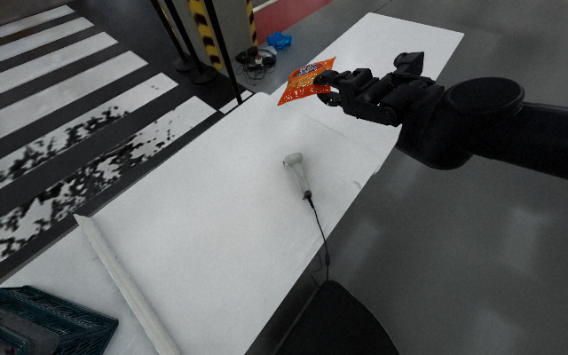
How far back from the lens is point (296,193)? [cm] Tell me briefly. Around 56.0 cm.
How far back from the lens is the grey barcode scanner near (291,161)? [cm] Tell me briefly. Around 52.8 cm.
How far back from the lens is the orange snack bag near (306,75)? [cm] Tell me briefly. Around 52.0 cm.
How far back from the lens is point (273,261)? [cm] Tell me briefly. Around 47.2 cm.
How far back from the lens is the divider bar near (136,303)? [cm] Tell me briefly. Around 41.8 cm.
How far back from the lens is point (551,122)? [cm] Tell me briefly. Around 19.3 cm.
